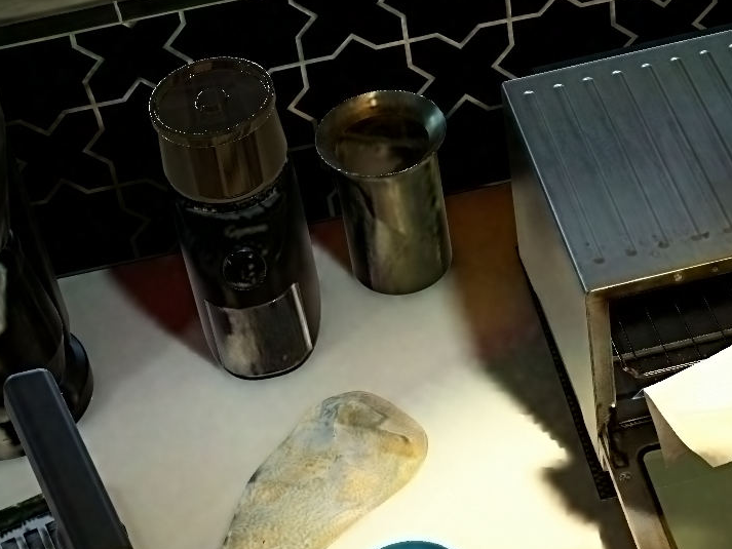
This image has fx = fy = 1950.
What's the spatial distance between the metal cylindrical container at (399, 189) and the coffee grinder at (202, 145) (meters)? Roughly is fine. 0.2
Could you check if the metal cylindrical container at (399, 189) is closer to the camera than 3.4 metres? Return a boolean. true
The point at (332, 271) or the point at (583, 530): which one is farther away from the camera? point at (332, 271)
Please tell me the depth of the coffee grinder at (202, 145) as seen from the camera. I need it in meters. Roughly is fine. 1.8
Could you tell me how far apart the point at (289, 75) and the point at (687, 150) really are (meters)? Roughly is fine. 0.4
Which of the two, the point at (687, 150) or the point at (131, 353), is further from the camera? point at (131, 353)
